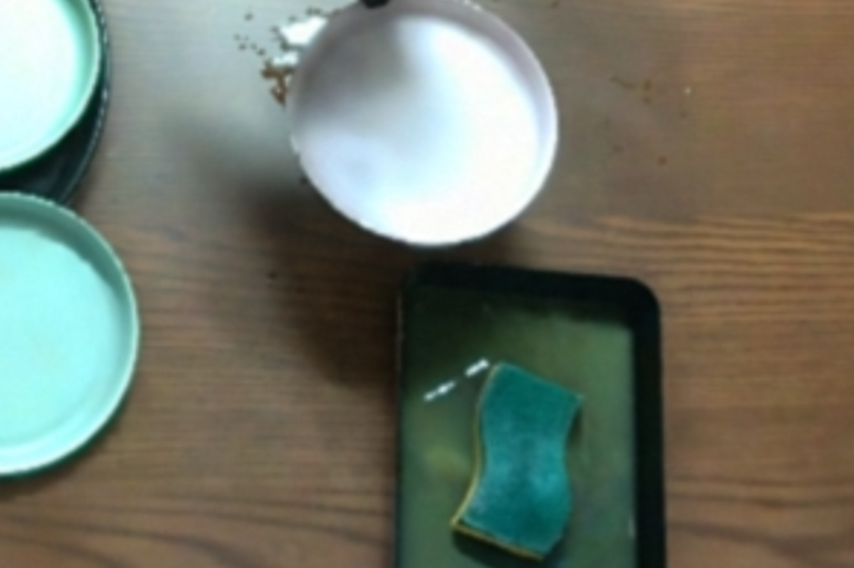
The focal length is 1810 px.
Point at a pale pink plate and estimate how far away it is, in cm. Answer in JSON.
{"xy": [425, 122], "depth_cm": 123.6}
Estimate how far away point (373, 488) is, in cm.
124.3
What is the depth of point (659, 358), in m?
1.26
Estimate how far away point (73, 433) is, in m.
1.22
